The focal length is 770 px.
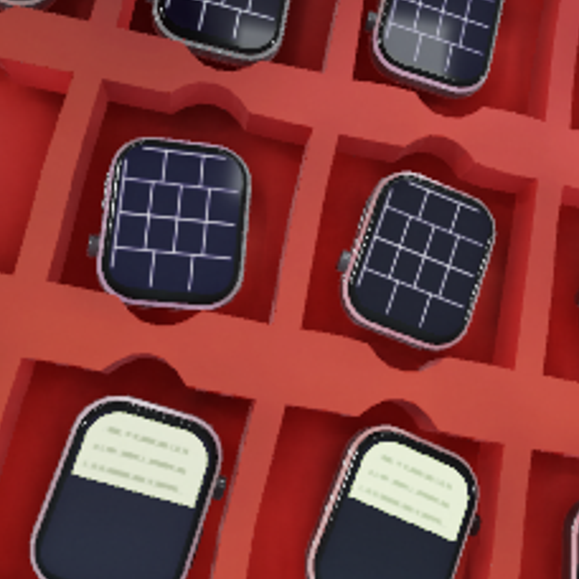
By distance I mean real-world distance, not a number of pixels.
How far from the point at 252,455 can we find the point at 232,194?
7.5 cm

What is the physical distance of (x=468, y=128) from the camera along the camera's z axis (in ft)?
0.776

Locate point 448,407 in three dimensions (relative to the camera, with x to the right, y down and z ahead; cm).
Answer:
(4.6, 3.3, 22.3)

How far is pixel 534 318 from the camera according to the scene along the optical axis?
22.9 cm

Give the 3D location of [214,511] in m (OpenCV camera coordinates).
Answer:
(-0.021, 0.062, 0.229)

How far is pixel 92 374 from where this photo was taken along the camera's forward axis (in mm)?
232

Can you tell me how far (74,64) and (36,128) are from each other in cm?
2.6

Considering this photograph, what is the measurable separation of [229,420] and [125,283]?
5.0 centimetres

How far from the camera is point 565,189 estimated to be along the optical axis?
0.240 meters

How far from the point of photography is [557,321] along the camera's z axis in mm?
249

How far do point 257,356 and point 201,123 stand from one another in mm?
78

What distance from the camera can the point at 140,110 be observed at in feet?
0.798

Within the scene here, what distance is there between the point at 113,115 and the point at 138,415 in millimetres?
92

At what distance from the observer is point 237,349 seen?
0.219 m

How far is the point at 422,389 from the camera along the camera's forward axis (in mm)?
223

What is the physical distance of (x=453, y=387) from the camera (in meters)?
0.224

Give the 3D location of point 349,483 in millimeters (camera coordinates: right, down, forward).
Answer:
(17, 54, 222)
